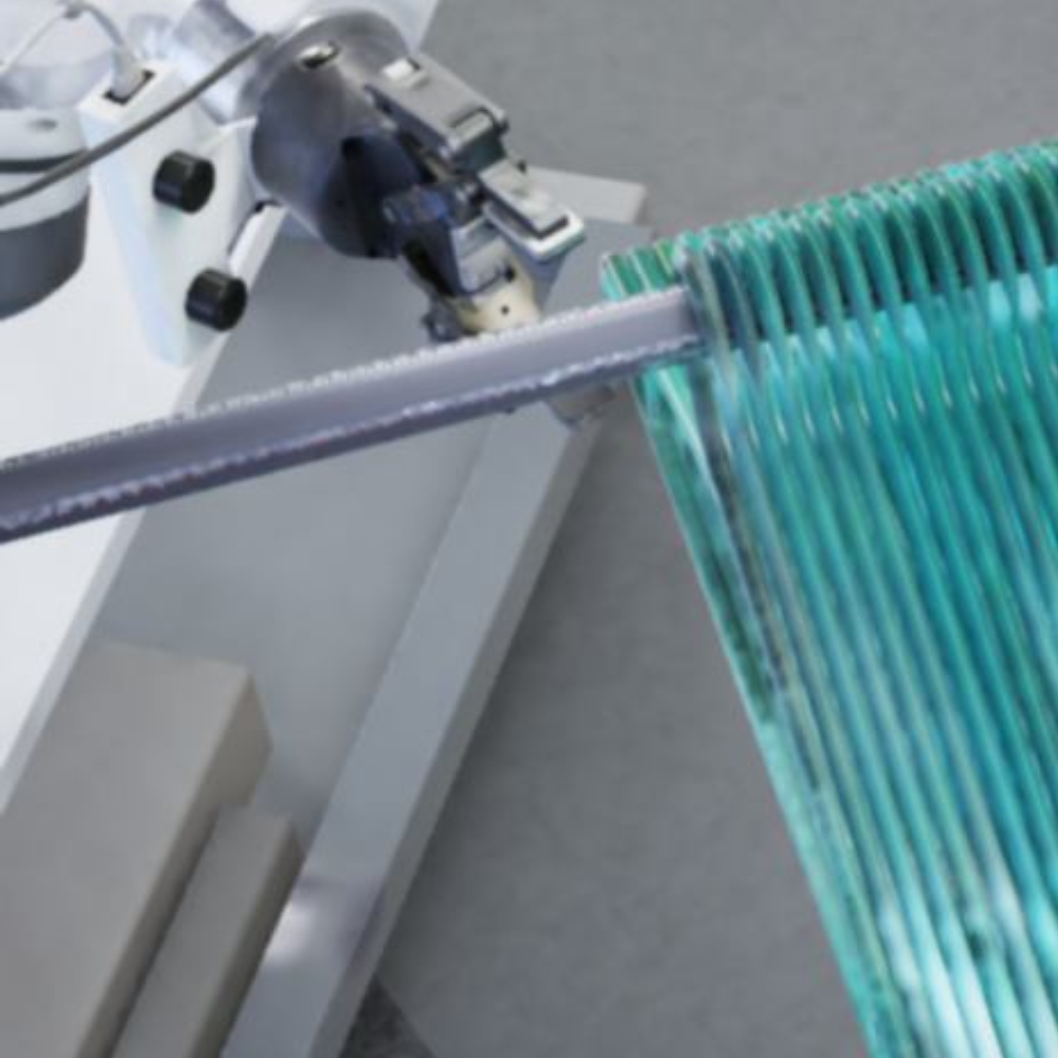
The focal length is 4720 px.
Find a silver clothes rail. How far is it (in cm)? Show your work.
Position in the image: (575, 354)
Edges: (335, 372), (356, 451)
Apparent size = sqrt((356 - 335)**2 + (451 - 372)**2) = 82 px
Actual size ~ 2.5 cm
Depth = focal length * actual size / apparent size = 4720 * 2.5 / 82 = 143.9 cm
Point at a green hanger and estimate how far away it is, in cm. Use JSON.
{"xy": [899, 1054], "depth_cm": 148.7}
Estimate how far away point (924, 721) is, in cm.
152.4
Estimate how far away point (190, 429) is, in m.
1.452
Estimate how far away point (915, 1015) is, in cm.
149.3
